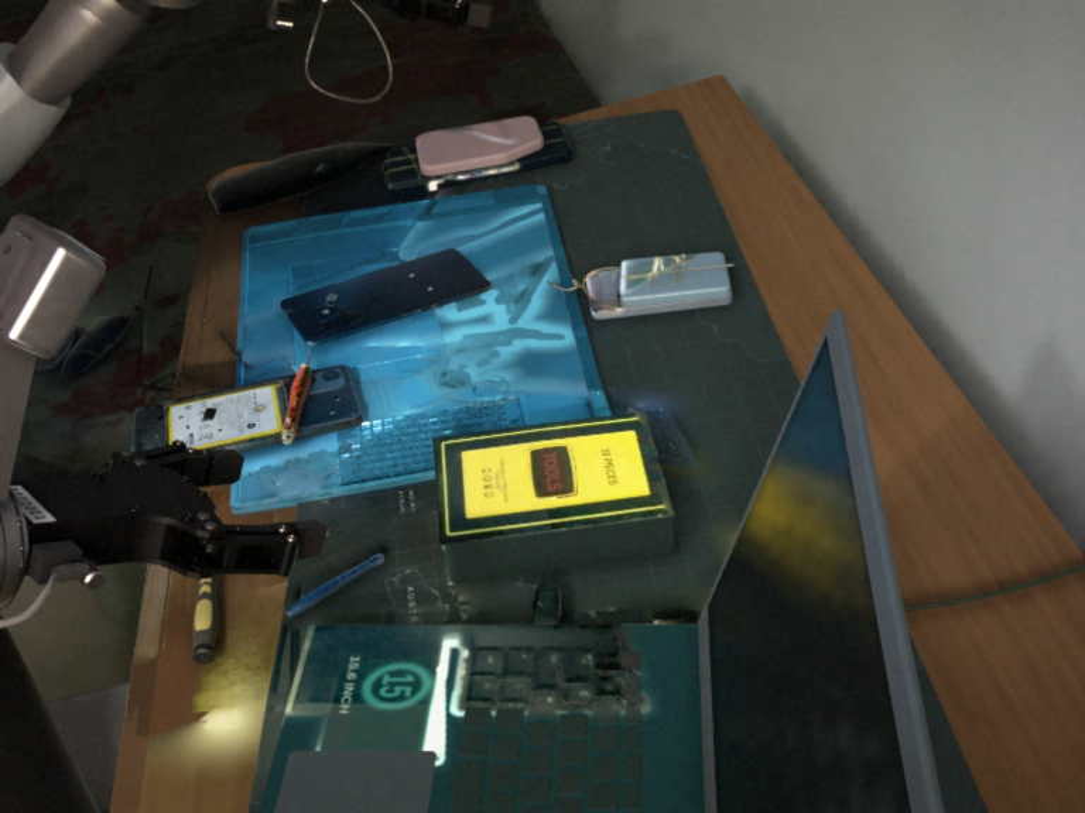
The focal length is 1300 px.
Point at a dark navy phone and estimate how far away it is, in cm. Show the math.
Pixel: (375, 291)
Edges: (292, 325), (474, 267)
Size in pixels = sqrt((474 - 292)^2 + (325 - 267)^2) = 191 px
True size: about 16.7 cm
Distance from the camera = focal length * true size / size in pixels = 1300 * 16.7 / 191 = 113.7 cm
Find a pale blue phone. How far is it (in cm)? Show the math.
Pixel: (671, 274)
Edges: (618, 283), (728, 274)
Size in pixels = sqrt((728 - 618)^2 + (283 - 274)^2) = 110 px
True size: about 9.1 cm
Distance from the camera = focal length * true size / size in pixels = 1300 * 9.1 / 110 = 107.5 cm
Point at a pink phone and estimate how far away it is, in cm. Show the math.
Pixel: (493, 146)
Edges: (418, 156), (542, 135)
Size in pixels = sqrt((542 - 418)^2 + (156 - 135)^2) = 126 px
True size: about 12.4 cm
Distance from the camera = focal length * true size / size in pixels = 1300 * 12.4 / 126 = 127.9 cm
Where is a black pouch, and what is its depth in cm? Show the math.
Pixel: (335, 161)
Edges: (213, 202), (387, 144)
Size in pixels = sqrt((387 - 213)^2 + (202 - 144)^2) = 183 px
True size: about 18.9 cm
Distance from the camera = focal length * true size / size in pixels = 1300 * 18.9 / 183 = 134.3 cm
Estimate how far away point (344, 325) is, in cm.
107.4
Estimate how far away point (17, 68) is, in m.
1.10
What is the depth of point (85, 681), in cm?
186.5
